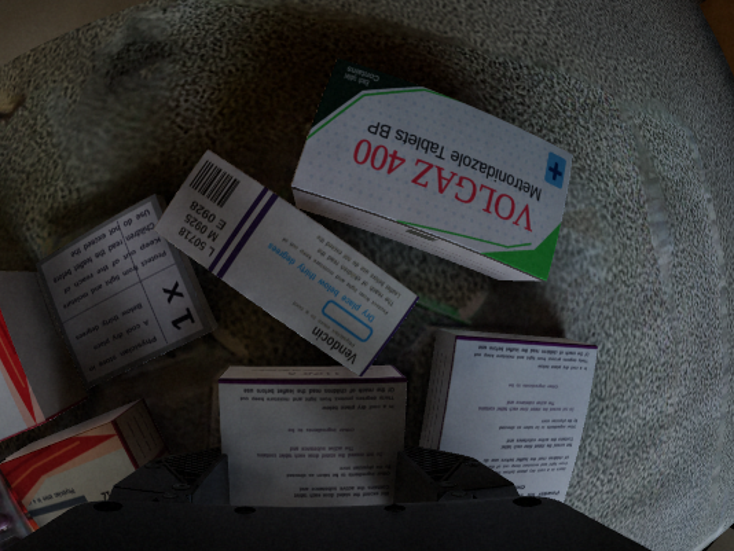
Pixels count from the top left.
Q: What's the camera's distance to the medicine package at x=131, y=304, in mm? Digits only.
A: 169
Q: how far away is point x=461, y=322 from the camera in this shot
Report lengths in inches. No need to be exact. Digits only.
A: 8
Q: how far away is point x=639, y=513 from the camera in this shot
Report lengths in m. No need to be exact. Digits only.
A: 0.22
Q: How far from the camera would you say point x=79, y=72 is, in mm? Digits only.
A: 177
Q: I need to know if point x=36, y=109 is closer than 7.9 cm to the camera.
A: No.
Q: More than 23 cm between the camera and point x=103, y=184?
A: No.
